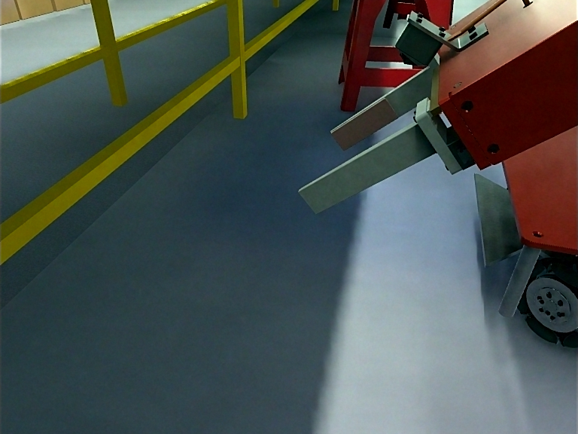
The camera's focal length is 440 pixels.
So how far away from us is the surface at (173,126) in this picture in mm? 1459 mm
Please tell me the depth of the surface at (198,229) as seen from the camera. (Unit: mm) 981 mm
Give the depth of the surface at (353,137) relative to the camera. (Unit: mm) 370 mm
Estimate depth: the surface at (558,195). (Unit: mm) 617 mm
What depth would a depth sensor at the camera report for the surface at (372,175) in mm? 270 mm
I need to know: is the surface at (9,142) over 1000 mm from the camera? yep
